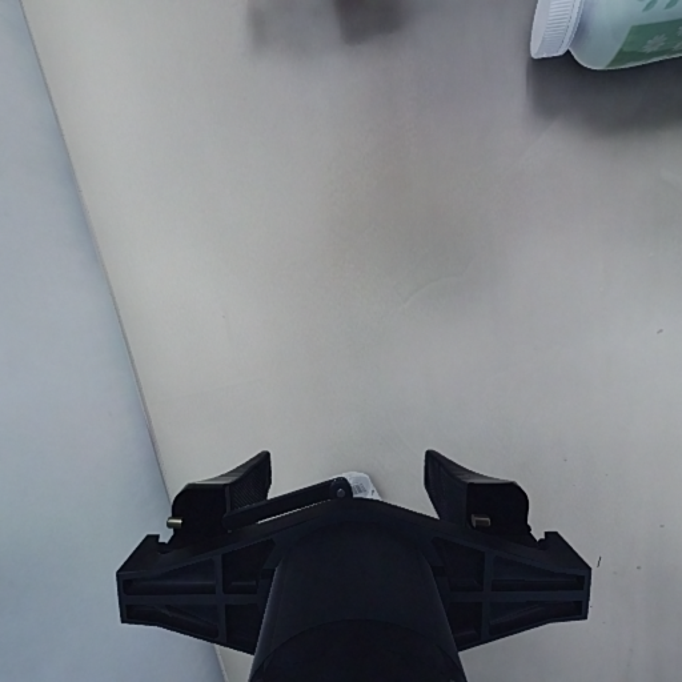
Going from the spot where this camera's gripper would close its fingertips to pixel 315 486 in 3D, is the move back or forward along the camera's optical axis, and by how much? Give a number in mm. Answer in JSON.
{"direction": "back", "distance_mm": 79}

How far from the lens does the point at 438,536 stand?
110 millimetres

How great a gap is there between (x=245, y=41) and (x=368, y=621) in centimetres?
40.1

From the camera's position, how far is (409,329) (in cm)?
31.0

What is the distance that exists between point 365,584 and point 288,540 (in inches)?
1.37

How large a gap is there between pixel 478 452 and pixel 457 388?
0.068 metres

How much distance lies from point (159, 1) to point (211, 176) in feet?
0.501

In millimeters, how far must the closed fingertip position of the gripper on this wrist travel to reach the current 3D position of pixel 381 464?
157

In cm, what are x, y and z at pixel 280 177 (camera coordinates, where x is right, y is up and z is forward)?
(-5.7, 15.2, 30.7)

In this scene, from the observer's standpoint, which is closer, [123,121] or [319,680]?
[319,680]

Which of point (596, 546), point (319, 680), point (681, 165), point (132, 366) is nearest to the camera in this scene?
point (319, 680)

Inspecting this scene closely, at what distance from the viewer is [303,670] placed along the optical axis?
2.69 inches

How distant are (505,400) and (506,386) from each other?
0.013 meters

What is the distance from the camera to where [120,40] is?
0.313 m

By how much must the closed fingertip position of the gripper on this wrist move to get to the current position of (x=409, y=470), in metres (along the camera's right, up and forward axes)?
(0.067, -0.056, 0.138)

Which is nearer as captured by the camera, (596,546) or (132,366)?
(596,546)

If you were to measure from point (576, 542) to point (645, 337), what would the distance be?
8.08 inches

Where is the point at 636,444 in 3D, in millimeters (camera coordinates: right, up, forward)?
(258, -90, 287)

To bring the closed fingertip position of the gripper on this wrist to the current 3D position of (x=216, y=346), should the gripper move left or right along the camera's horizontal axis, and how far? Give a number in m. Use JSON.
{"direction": "left", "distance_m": 0.141}

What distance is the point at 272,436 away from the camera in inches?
14.55

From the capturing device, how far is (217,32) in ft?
0.958

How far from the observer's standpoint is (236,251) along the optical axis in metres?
0.332

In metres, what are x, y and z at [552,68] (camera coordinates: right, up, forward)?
(0.158, 0.203, 0.245)

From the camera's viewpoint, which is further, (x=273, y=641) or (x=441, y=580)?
(x=441, y=580)

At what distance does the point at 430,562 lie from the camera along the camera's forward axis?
4.39 inches

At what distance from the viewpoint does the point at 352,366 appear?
1.085 feet

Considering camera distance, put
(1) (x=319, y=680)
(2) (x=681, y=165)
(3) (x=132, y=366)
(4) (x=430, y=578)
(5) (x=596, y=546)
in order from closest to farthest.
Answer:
1. (1) (x=319, y=680)
2. (4) (x=430, y=578)
3. (2) (x=681, y=165)
4. (5) (x=596, y=546)
5. (3) (x=132, y=366)
